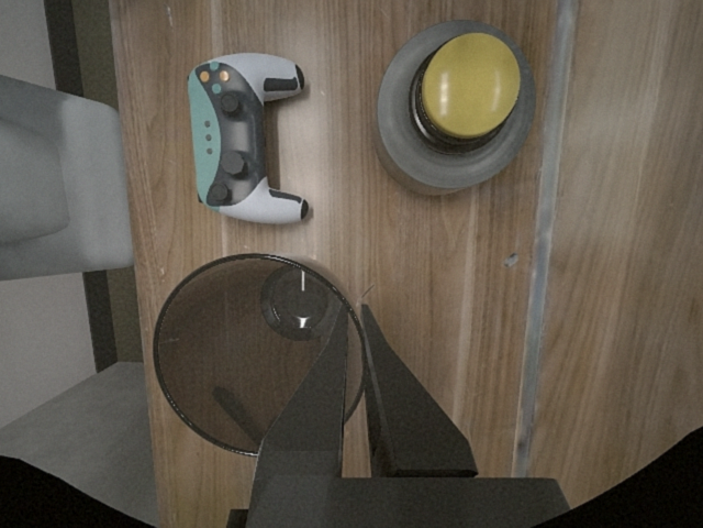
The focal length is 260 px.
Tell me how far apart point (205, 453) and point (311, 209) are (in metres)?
0.347

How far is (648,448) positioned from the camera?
1.100 feet

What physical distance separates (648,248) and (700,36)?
21.0 centimetres

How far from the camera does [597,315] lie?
1.020ft

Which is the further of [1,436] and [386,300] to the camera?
[1,436]

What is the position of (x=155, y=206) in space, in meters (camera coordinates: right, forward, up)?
(-0.225, 0.293, 0.066)

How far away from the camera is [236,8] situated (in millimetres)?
265

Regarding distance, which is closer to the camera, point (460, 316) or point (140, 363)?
point (460, 316)

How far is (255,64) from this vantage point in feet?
0.766

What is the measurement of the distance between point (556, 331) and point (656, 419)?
171 mm

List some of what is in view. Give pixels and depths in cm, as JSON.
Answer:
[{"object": "game controller", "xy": [229, 125], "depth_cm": 23.7}, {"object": "yellow button", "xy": [457, 94], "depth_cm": 19.6}]

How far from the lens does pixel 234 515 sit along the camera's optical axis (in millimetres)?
88

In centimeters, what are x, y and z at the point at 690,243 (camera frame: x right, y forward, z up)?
(37.1, 29.9, 2.2)

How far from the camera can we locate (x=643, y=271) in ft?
0.996

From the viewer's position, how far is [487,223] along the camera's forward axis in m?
0.296

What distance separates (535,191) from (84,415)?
1442 millimetres

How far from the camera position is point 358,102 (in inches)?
10.94

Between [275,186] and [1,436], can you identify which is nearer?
[275,186]
